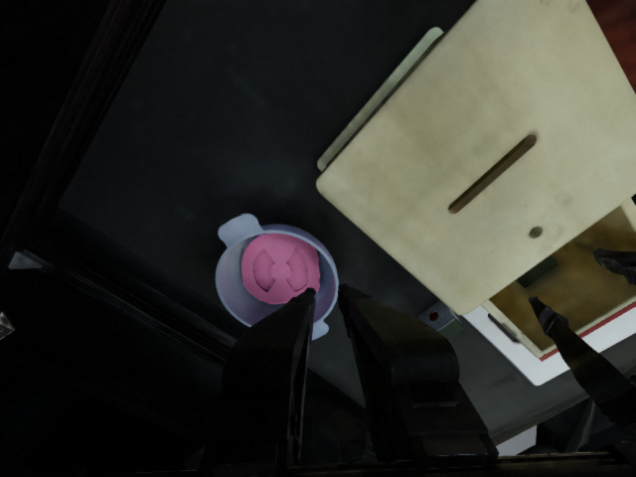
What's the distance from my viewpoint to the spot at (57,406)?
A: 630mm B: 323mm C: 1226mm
B
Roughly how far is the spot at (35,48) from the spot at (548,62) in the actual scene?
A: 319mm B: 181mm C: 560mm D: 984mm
A
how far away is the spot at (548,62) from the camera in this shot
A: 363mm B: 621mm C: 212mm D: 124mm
D
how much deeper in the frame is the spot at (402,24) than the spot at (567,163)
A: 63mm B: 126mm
A
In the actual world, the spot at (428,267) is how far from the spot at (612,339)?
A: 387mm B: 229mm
A
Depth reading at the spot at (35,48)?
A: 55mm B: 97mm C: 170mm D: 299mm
C
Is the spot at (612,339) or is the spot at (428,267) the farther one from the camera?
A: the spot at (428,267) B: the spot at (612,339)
B
